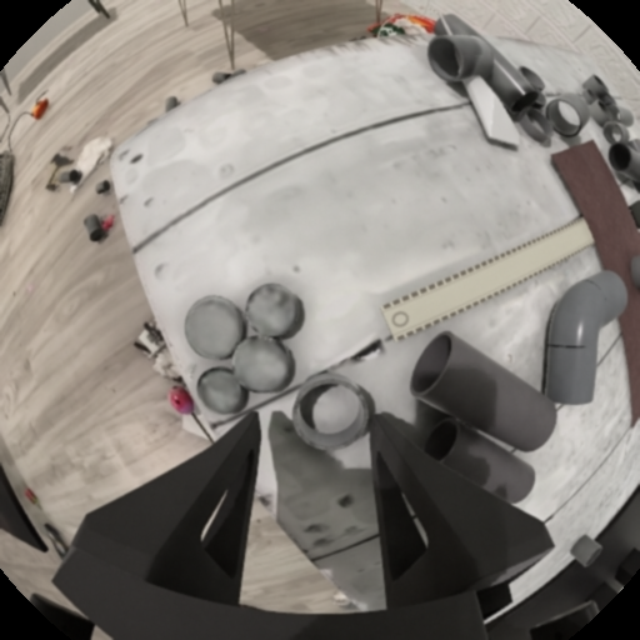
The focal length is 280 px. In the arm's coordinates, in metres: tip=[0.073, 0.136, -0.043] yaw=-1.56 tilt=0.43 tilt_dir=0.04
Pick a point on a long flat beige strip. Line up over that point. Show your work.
Long flat beige strip: at (481, 276)
Where the gripper would land: (316, 415)
Gap right in the image ≈ 0.076 m
Gap up in the image ≈ 0.064 m
Image right, in the arm's axes = (cos(yaw), sin(yaw)) = (cos(-1.56), sin(-1.56)) = (0.011, -1.000)
Image up, in the arm's axes = (-sin(yaw), cos(yaw)) = (1.000, 0.011)
Move = gap right · image right + gap up · image up = 0.076 · (0.011, -1.000) + 0.064 · (1.000, 0.011) = (0.065, -0.075) m
Goal = tip + move = (0.073, 0.136) + (0.065, -0.075) = (0.138, 0.061) m
Length of the move = √(0.065² + (-0.075)²) = 0.099 m
Lined up before the move (within 0.02 m)? 0.099 ≥ 0.02, so no
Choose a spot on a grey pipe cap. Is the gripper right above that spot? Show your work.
Grey pipe cap: at (265, 370)
Where the gripper would land: (316, 415)
Gap right in the image ≈ -0.022 m
Gap up in the image ≈ 0.020 m
Image right, in the arm's axes = (cos(yaw), sin(yaw)) = (cos(-1.56), sin(-1.56)) = (0.011, -1.000)
Image up, in the arm's axes = (-sin(yaw), cos(yaw)) = (1.000, 0.011)
Move = gap right · image right + gap up · image up = -0.022 · (0.011, -1.000) + 0.020 · (1.000, 0.011) = (0.020, 0.022) m
Goal = tip + move = (0.073, 0.136) + (0.020, 0.022) = (0.093, 0.158) m
Length of the move = √(0.020² + 0.022²) = 0.030 m
Lined up (within 0.02 m)? 0.030 ≥ 0.02, so no
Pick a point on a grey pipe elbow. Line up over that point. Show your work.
Grey pipe elbow: at (605, 288)
Where the gripper would land: (316, 415)
Gap right in the image ≈ 0.148 m
Gap up in the image ≈ 0.061 m
Image right, in the arm's axes = (cos(yaw), sin(yaw)) = (cos(-1.56), sin(-1.56)) = (0.011, -1.000)
Image up, in the arm's axes = (-sin(yaw), cos(yaw)) = (1.000, 0.011)
Move = gap right · image right + gap up · image up = 0.148 · (0.011, -1.000) + 0.061 · (1.000, 0.011) = (0.063, -0.147) m
Goal = tip + move = (0.073, 0.136) + (0.063, -0.147) = (0.136, -0.011) m
Length of the move = √(0.063² + (-0.147)²) = 0.160 m
Lined up before the move (within 0.02 m)? 0.160 ≥ 0.02, so no
